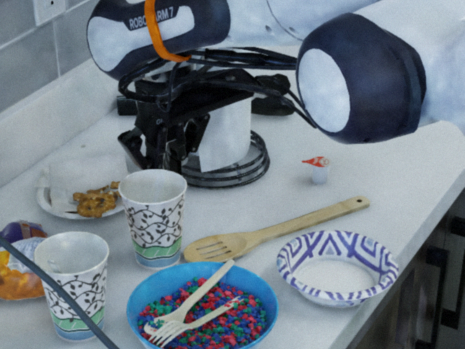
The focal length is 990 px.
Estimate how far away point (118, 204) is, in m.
1.423
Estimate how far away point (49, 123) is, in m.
1.566
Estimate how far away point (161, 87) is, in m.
1.242
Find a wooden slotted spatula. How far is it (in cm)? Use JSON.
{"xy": [201, 247], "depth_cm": 134.3}
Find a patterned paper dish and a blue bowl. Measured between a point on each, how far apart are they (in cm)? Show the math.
Patterned paper dish: pixel (320, 261), depth ≈ 131.6 cm
Blue bowl: pixel (159, 285), depth ≈ 120.1 cm
Offset across the image ≈ 21.3 cm
Depth offset = 131.6 − 120.1 = 11.5 cm
Straight-line distance = √(offset across the image² + depth offset²) = √(21.3² + 11.5²) = 24.2 cm
